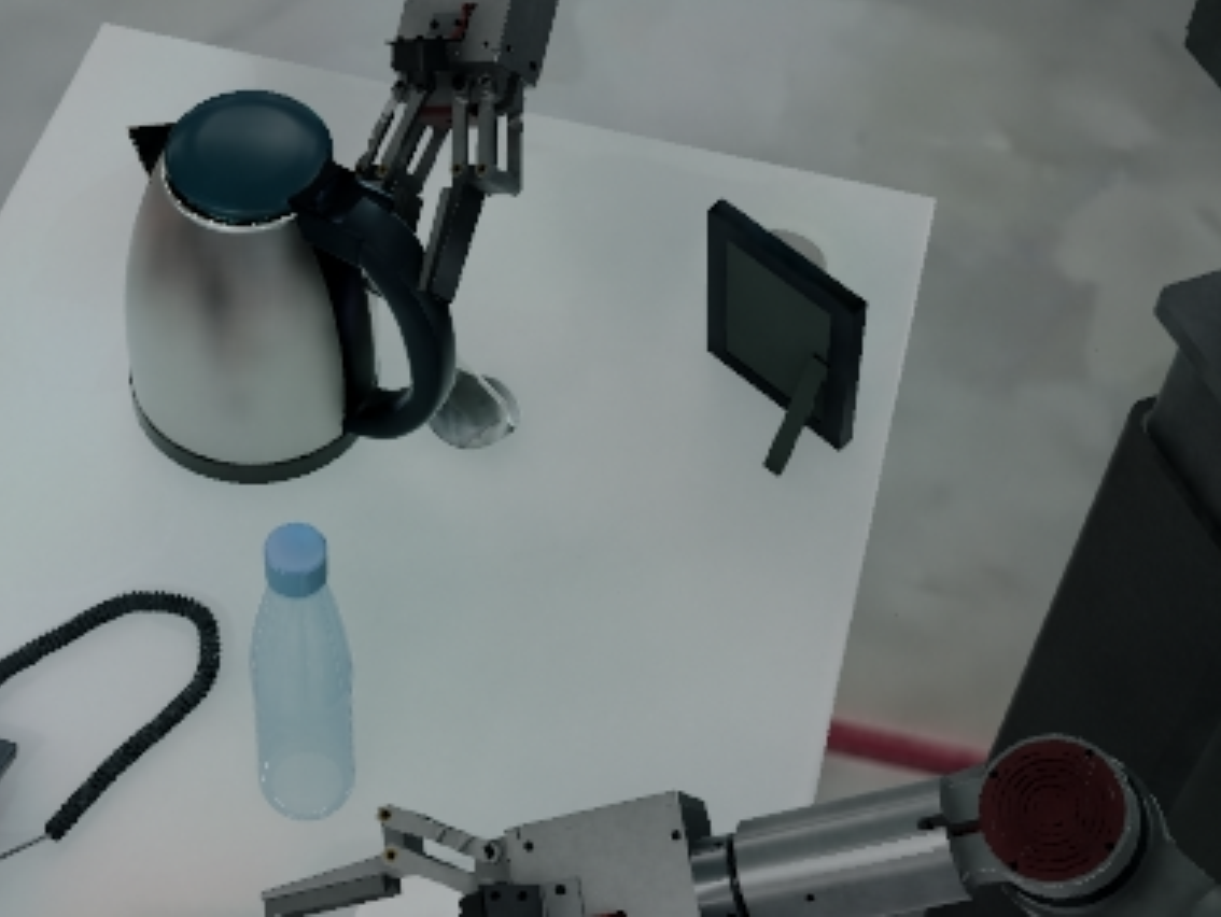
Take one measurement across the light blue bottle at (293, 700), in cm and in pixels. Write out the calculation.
Real size: about 5.3 cm
Edge pixels: (252, 700), (355, 700)
Size in pixels = 355 - 252 = 103 px
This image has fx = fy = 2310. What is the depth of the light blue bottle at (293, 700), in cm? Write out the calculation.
Depth = focal length * real size / size in pixels = 2310 * 5.3 / 103 = 118.9 cm
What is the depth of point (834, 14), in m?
2.830
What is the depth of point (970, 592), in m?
2.305
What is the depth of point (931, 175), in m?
2.662
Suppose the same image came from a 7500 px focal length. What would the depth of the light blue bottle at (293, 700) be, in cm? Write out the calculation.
Depth = focal length * real size / size in pixels = 7500 * 5.3 / 103 = 385.9 cm
